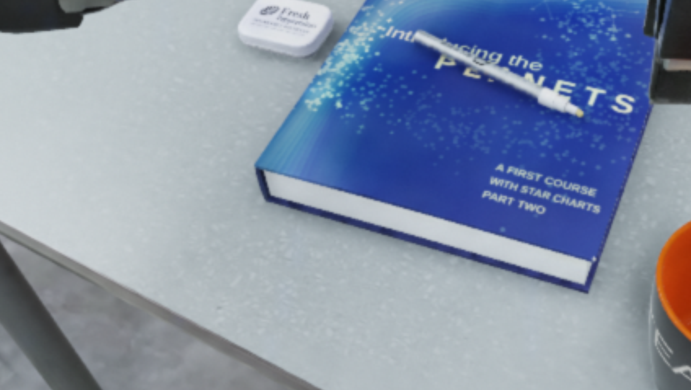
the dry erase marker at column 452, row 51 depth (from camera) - 59.9 centimeters.
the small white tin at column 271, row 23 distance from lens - 68.2 centimeters.
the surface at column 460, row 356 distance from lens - 50.6 centimeters.
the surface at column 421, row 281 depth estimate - 54.1 centimeters.
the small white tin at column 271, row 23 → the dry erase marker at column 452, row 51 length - 14.8 centimeters.
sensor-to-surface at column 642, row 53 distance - 58.9 centimeters.
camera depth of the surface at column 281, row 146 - 57.6 centimeters.
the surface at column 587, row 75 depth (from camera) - 58.2 centimeters.
